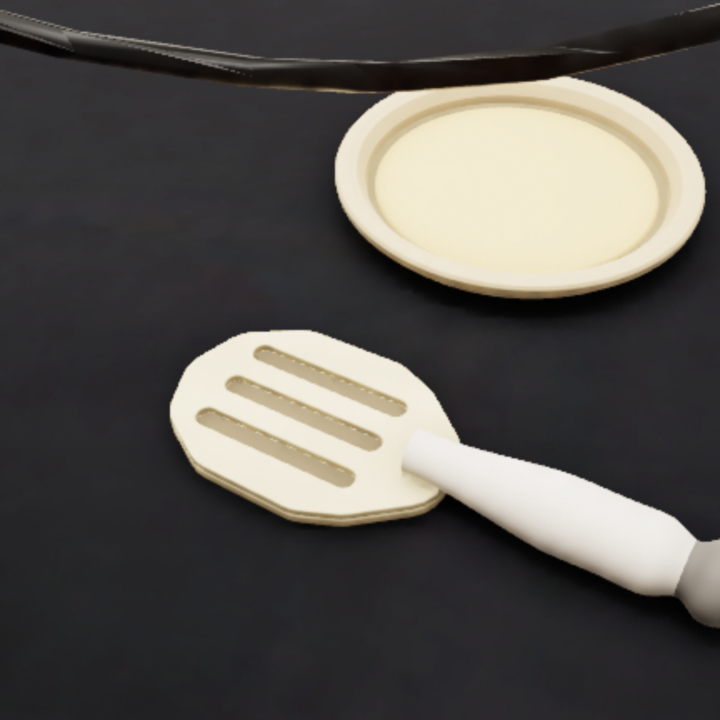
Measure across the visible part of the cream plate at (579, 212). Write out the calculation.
Actual size ≈ 12.7 cm
Opposite edges: (343, 207), (703, 174)
Size in the image = √((703 − 343)² + (207 − 174)²) = 362 px
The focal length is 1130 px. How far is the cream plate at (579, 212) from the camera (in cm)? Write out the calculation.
Distance from the camera = focal length × actual size ÷ size in the image = 1130 × 12.7 ÷ 362 = 39.6 cm
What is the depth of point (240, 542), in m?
0.304
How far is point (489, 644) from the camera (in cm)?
28.1
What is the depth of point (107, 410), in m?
0.338
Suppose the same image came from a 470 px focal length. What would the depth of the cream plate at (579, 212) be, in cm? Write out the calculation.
Distance from the camera = focal length × actual size ÷ size in the image = 470 × 12.7 ÷ 362 = 16.5 cm
